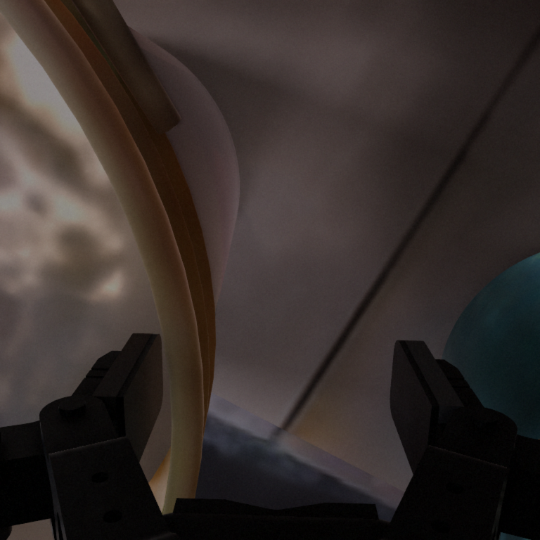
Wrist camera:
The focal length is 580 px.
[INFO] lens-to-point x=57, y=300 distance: 8.1 in
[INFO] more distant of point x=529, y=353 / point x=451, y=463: point x=529, y=353
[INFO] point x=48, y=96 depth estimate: 7.2 in
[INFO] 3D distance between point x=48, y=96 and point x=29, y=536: 7.1 in
